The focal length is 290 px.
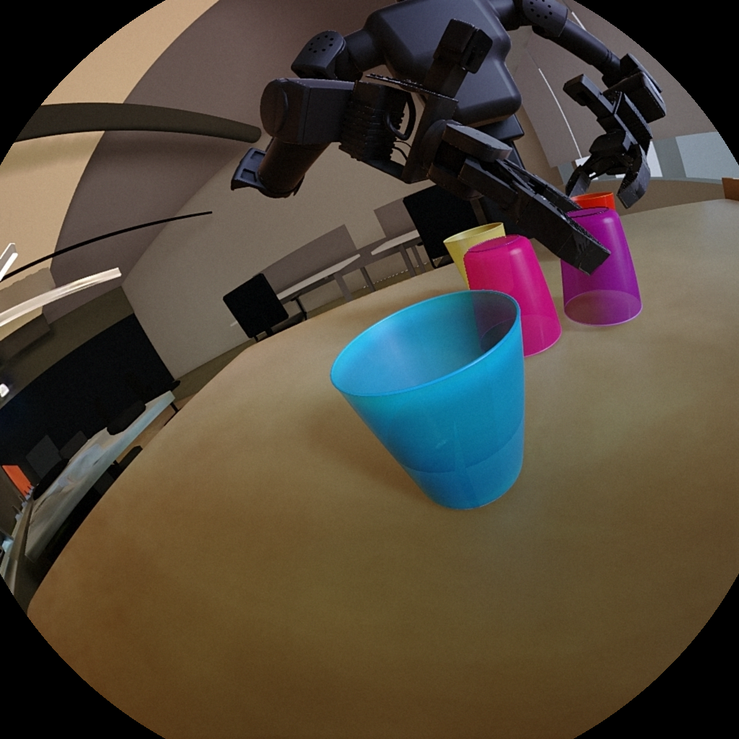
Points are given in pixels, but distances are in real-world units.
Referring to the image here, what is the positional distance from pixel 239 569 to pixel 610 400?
0.816 ft

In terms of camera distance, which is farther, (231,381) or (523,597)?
(231,381)

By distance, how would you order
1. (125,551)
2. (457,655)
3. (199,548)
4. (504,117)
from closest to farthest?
(457,655) < (199,548) < (125,551) < (504,117)

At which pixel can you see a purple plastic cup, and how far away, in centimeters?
(615, 282), 15.5 centimeters

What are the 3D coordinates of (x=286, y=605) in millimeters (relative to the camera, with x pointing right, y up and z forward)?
(-43, -122, 111)

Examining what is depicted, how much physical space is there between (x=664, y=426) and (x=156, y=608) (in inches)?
13.54

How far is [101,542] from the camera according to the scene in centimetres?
22.0

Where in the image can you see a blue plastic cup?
[471,416]

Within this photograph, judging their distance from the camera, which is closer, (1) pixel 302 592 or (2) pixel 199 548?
(1) pixel 302 592

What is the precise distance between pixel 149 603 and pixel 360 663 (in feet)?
0.605

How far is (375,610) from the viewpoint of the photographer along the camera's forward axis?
97 millimetres

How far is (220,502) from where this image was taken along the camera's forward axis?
21.4 cm

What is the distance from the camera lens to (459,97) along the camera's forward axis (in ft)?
1.155

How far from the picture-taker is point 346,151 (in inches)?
9.72

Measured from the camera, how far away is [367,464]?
18.7 centimetres

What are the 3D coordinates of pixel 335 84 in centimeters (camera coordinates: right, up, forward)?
(-3.8, 32.3, 21.5)

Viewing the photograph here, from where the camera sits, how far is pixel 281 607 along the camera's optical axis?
0.111 m

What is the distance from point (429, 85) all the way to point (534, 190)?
138 mm

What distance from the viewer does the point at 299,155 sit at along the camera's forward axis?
311mm
